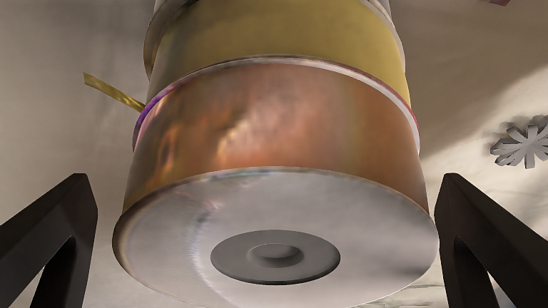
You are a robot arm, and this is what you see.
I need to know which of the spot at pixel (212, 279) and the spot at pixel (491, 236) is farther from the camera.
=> the spot at pixel (212, 279)
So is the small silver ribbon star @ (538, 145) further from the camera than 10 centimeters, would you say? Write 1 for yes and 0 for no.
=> 1
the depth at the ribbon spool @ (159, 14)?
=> roughly 13.0 centimeters
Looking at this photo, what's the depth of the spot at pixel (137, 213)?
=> roughly 9.9 centimeters
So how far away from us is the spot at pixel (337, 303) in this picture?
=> roughly 13.6 centimeters
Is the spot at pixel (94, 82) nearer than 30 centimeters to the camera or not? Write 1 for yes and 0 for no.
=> 1
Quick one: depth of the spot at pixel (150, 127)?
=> roughly 11.0 centimeters
